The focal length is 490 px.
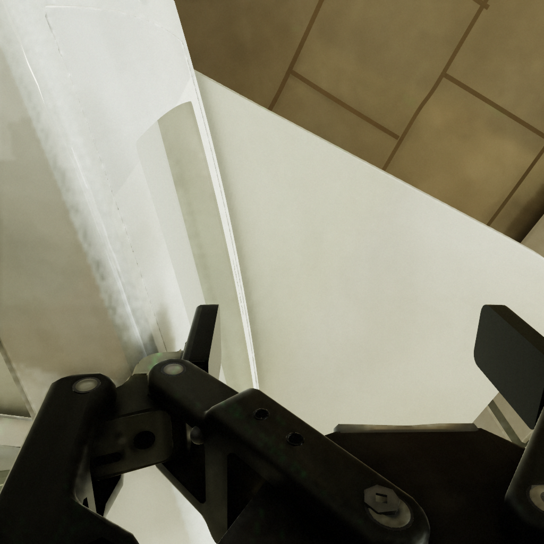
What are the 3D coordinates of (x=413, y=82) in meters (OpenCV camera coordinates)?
(0.318, -0.428, 1.100)

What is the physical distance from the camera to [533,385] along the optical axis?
130mm

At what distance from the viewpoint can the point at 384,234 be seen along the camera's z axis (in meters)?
0.448

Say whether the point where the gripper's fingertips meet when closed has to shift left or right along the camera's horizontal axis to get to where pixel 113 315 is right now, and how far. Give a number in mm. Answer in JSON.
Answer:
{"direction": "left", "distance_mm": 67}

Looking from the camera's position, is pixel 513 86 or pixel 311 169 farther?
pixel 513 86

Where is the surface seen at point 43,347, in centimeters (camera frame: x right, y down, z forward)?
(-6.2, 2.1, 13.2)

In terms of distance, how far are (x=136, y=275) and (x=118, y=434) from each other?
0.149 feet

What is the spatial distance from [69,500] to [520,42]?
127.4 cm

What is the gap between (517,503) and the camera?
0.239 ft

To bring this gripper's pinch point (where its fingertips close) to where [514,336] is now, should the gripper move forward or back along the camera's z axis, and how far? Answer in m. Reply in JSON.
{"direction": "back", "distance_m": 0.033}

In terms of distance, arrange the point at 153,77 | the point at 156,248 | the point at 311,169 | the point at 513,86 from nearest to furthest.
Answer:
the point at 156,248 → the point at 153,77 → the point at 311,169 → the point at 513,86

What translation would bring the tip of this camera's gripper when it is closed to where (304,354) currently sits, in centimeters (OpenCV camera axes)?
(0.8, 6.9, 32.6)

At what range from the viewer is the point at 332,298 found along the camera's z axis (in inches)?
18.64

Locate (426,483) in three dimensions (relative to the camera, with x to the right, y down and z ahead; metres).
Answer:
(0.027, 0.037, 0.085)

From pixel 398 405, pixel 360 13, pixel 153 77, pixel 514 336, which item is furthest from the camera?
pixel 360 13

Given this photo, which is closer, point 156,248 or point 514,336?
point 514,336

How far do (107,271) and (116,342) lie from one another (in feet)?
0.068

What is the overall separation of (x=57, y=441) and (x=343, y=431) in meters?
0.055

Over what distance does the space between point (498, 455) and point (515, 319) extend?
0.065 metres

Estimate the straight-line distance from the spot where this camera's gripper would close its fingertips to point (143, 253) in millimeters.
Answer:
72

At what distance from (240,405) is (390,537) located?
36 millimetres

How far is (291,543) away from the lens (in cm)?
7.3

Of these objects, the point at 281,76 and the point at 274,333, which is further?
the point at 281,76

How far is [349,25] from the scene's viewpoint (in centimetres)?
104.9

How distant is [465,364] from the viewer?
51.0 centimetres

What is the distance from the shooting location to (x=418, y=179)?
1.193m

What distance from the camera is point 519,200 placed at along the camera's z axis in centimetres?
122.3
